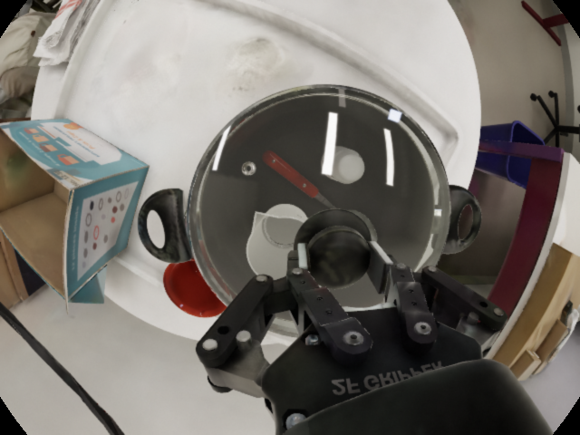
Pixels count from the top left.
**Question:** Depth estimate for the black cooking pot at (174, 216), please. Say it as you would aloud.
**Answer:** twenty-one centimetres

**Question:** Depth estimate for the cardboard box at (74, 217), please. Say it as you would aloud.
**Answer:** seventeen centimetres

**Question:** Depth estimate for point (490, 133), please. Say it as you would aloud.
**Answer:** seventy-six centimetres

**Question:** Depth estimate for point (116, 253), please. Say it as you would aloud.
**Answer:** thirty-one centimetres

